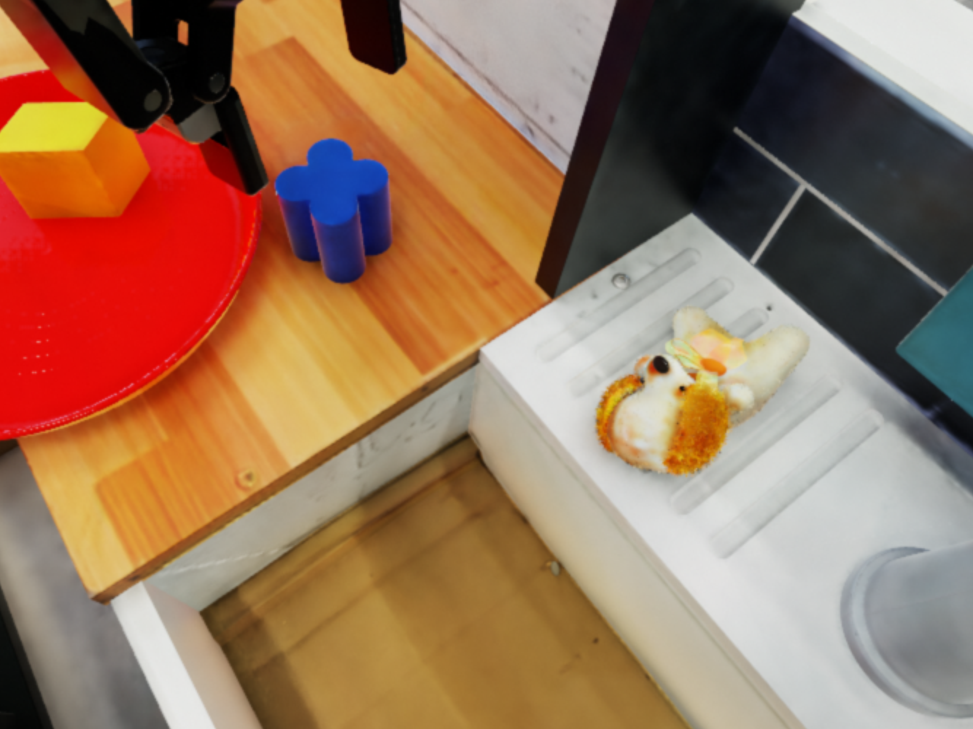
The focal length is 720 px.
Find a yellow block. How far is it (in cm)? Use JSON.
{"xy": [26, 155], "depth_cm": 27.9}
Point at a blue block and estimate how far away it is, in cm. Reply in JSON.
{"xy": [318, 228], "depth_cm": 26.8}
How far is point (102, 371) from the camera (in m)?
0.28
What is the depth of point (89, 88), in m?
0.17
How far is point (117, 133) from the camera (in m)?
0.29
